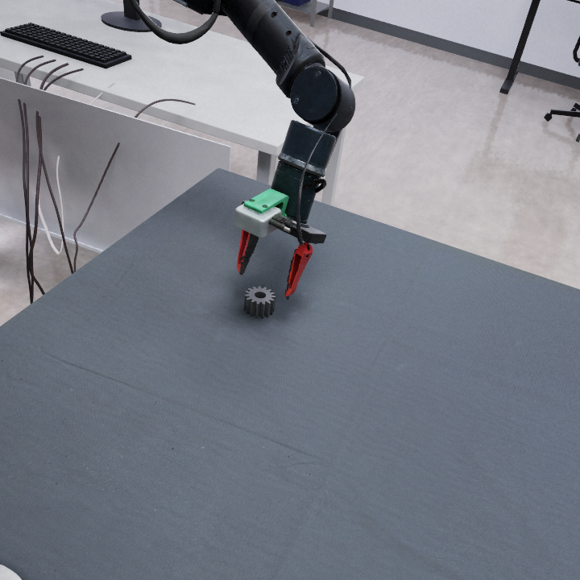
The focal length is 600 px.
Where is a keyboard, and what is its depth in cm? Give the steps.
Location: (73, 43)
Endpoints: (10, 27), (123, 62)
Span in the image = sqrt((123 - 10)**2 + (62 - 27)**2) = 118 px
Real span ~ 36.2 cm
Distance = focal length * real span / span in the image = 600 * 36.2 / 118 = 184.1 cm
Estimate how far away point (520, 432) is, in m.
0.758
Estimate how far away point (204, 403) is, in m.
0.702
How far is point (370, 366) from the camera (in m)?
0.800
